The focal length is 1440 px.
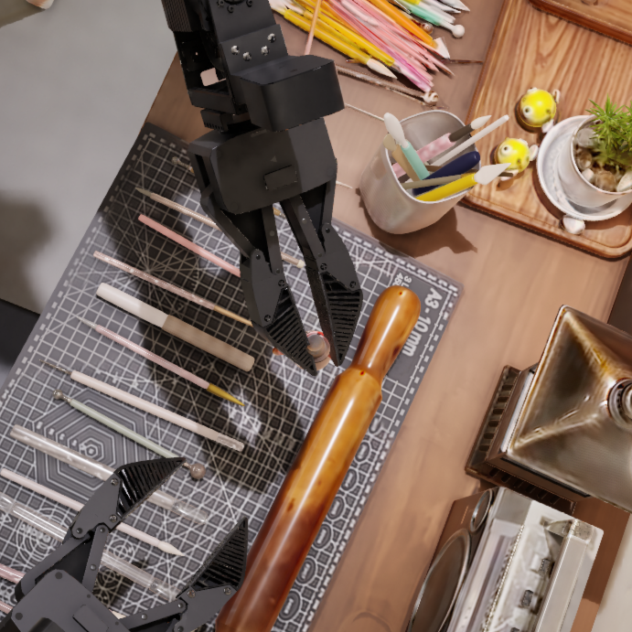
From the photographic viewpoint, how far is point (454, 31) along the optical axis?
1263 mm

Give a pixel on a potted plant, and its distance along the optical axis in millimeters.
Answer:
[594,146], 1207 millimeters

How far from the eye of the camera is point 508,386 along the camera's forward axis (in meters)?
1.188

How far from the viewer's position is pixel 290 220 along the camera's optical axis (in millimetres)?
954

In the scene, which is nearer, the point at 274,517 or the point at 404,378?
the point at 274,517

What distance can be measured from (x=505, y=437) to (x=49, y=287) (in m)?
0.928

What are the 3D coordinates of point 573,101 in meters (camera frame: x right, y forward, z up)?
(0.228, 1.272, 0.190)

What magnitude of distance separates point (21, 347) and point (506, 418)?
0.651 metres

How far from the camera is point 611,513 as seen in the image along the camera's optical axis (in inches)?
47.37

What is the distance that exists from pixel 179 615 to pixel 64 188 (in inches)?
44.21

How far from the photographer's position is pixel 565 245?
4.092 ft

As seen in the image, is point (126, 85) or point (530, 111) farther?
point (126, 85)

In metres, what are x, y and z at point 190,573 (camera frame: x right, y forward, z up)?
(-0.098, 1.125, -0.201)

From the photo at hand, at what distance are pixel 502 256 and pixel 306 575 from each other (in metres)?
0.320

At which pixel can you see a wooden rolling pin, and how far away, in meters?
(304,477), 1.119 meters

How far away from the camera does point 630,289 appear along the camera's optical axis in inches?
48.18

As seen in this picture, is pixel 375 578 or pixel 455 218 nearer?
pixel 375 578

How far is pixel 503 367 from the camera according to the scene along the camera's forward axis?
121.1 centimetres

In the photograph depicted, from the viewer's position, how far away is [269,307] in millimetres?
937
